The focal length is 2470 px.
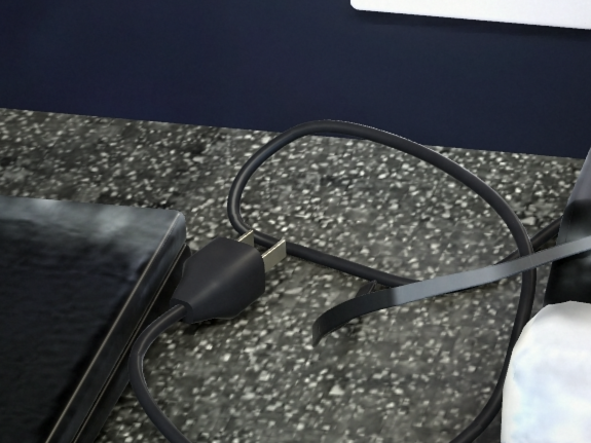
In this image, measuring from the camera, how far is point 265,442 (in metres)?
0.727

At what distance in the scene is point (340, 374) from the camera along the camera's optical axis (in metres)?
0.754

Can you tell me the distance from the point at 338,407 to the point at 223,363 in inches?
1.72

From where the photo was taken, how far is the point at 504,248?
81.0 centimetres

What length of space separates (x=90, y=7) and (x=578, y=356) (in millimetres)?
295

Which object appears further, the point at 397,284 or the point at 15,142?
the point at 15,142

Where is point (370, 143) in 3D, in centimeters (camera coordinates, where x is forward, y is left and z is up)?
(87.4, -2.7, 2.8)

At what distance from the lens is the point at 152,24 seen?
0.875 m

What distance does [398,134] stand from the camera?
34.31 inches

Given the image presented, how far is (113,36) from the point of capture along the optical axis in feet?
2.894

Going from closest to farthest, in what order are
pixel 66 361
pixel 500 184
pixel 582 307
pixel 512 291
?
pixel 582 307
pixel 66 361
pixel 512 291
pixel 500 184

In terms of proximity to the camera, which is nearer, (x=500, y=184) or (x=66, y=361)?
(x=66, y=361)

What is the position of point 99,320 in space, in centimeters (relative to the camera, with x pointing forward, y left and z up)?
(74.6, 5.9, -3.0)

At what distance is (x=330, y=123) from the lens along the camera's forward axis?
0.811 metres

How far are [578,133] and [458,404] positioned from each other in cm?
15.0

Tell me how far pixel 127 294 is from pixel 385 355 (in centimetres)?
8.2

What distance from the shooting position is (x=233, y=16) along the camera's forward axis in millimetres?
864

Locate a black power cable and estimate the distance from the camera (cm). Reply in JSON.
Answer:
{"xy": [202, 296], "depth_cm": 76.8}
